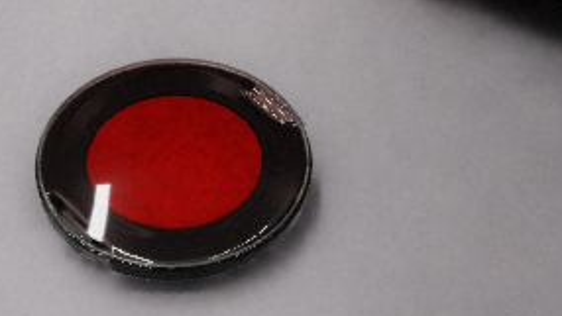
So how much further back is the point at 439,10 than the point at 539,309, then, in inches? Number only.
2.4
From the viewpoint of this shot, is the point at 91,281 under 5 inches away? (yes/no)
No
If I'm looking through this camera, how far away is the point at 274,8, in inches? Number only.
10.6
